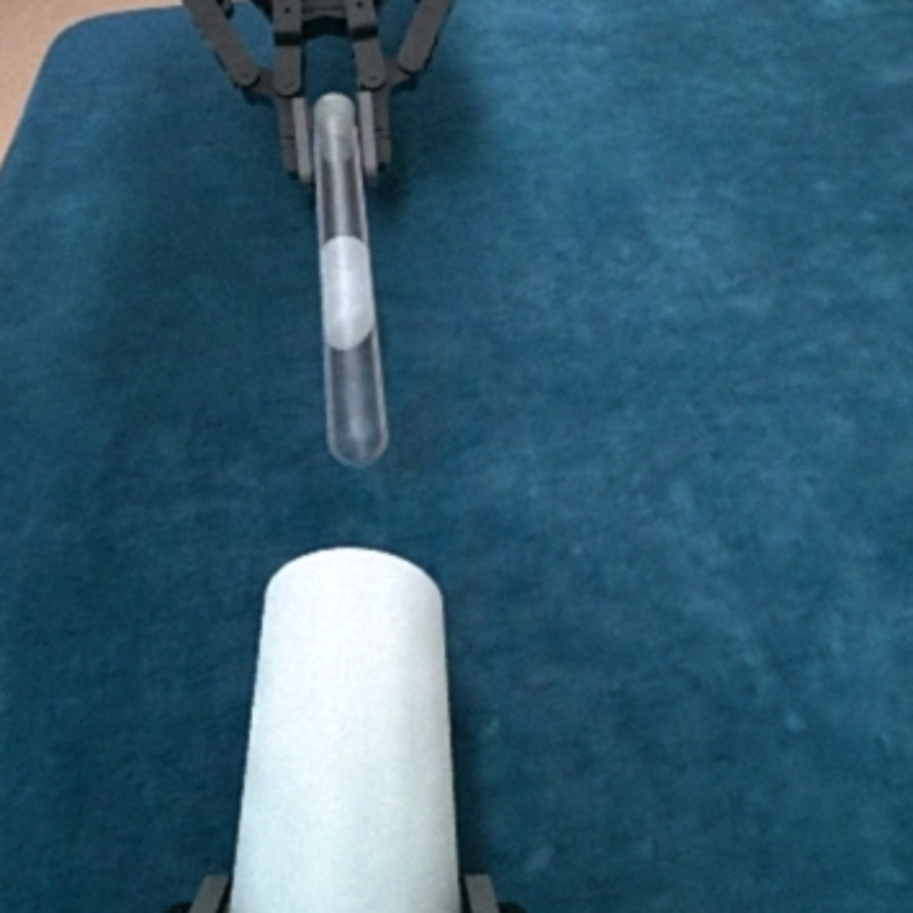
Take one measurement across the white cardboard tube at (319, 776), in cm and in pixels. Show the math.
Real span ≈ 4.4 cm
Edges: (244, 776), (451, 776)
Apparent span = 451 − 244 = 207 px
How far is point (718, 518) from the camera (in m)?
0.32
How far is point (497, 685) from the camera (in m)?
0.28
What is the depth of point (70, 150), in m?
0.50
